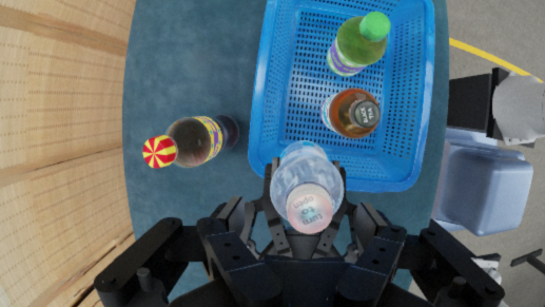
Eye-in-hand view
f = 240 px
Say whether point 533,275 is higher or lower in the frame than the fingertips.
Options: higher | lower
lower
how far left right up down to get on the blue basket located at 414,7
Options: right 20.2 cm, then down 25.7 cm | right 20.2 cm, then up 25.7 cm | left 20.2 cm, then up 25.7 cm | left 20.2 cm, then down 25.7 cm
right 20.2 cm, then up 25.7 cm
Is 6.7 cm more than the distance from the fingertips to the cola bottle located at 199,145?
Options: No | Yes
No
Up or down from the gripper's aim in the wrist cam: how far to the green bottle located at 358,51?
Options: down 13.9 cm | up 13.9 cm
up 13.9 cm
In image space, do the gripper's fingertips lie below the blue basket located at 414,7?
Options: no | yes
yes
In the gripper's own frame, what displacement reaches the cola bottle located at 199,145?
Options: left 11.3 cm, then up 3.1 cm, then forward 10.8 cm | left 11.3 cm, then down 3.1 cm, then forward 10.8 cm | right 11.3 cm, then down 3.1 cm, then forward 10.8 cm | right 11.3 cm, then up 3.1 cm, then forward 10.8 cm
left 11.3 cm, then up 3.1 cm, then forward 10.8 cm
